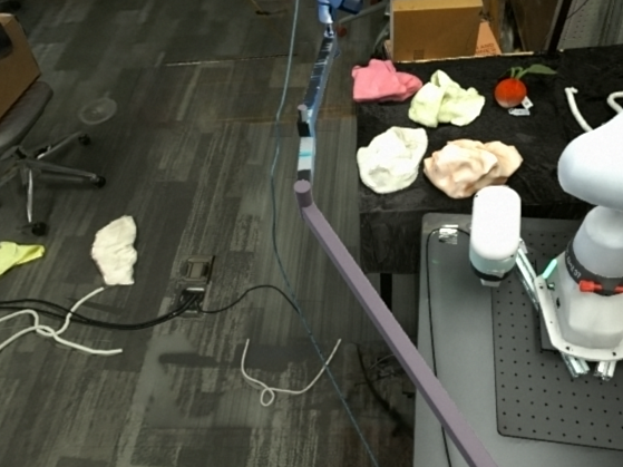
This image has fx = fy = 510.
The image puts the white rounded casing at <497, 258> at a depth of 0.91 m.
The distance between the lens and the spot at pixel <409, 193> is 1.29 m.
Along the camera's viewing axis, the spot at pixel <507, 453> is 0.91 m out.
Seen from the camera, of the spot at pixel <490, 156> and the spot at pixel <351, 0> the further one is the spot at pixel <490, 156>.
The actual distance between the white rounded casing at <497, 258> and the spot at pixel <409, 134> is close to 0.56 m.
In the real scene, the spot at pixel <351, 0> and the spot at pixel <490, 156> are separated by 0.60 m, point to point.
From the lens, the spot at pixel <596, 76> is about 1.44 m away.
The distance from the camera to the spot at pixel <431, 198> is 1.28 m.
